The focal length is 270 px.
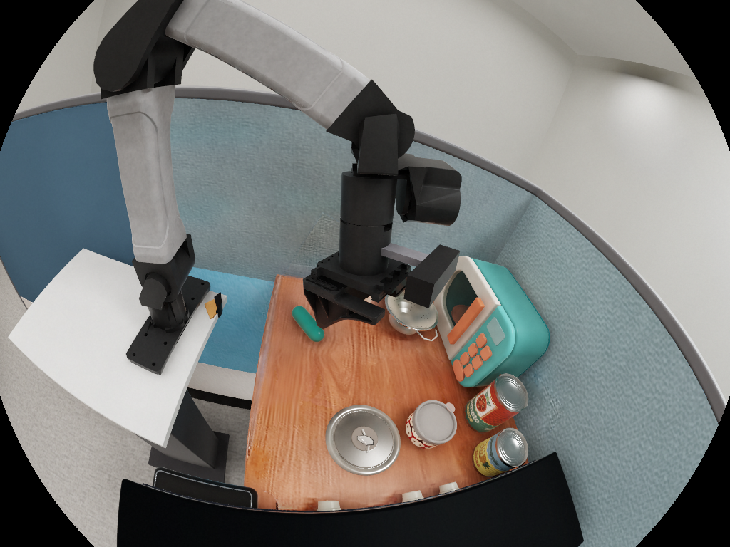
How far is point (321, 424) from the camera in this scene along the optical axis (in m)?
0.302

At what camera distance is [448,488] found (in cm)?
24.2

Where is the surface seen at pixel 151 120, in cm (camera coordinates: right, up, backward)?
(-19.9, 14.2, -16.1)

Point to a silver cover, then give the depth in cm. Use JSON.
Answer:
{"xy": [367, 436], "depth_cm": 30.1}

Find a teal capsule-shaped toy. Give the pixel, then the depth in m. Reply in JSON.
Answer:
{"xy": [306, 320], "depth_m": 0.398}

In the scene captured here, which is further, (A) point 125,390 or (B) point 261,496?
(A) point 125,390

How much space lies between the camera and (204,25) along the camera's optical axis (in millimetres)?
115

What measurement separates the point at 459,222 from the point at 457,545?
476 millimetres

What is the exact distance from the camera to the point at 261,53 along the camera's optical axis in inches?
5.77

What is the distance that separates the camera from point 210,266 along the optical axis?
1.534 feet

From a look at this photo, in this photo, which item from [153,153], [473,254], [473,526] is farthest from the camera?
[473,254]

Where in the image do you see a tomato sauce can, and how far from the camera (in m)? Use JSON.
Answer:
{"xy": [475, 417], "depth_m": 0.340}

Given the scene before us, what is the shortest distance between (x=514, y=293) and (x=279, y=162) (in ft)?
1.443

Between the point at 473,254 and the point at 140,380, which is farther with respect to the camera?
the point at 473,254

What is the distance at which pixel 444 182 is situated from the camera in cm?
24.8

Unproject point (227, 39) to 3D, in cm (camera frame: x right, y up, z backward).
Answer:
(-10.9, 18.6, -13.2)

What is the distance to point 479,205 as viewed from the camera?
0.440 metres

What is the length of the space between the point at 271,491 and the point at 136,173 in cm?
36.9

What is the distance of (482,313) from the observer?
1.280ft

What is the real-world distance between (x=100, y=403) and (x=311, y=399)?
12.49 inches
